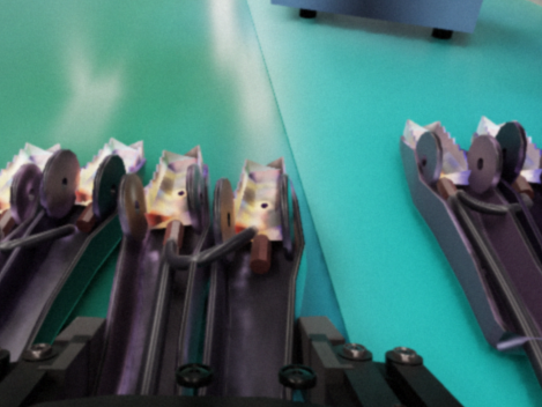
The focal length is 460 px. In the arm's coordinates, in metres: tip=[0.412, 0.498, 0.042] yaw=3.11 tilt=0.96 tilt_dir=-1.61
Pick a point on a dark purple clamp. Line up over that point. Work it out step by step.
Dark purple clamp: pixel (527, 212)
Where the gripper would land: (203, 385)
Offset right in the image ~ 0.114 m
Offset up in the image ~ 0.051 m
Image right, in the arm's axes = (cos(yaw), sin(yaw)) = (cos(3.11), sin(3.11)) = (-1.000, 0.032)
Image up, in the arm's axes = (-sin(yaw), cos(yaw)) = (-0.032, -1.000)
Move = offset right * image right + offset up * image up = 0.114 * (-1.000, 0.032) + 0.051 * (-0.032, -1.000) = (-0.116, -0.047) m
New position = tip + move = (0.412, 0.498) + (-0.116, -0.047) = (0.296, 0.451) m
Distance to move = sqrt((-0.116)**2 + (-0.047)**2) = 0.125 m
Lined up before moving (within 0.02 m)? 0.125 >= 0.02, so no
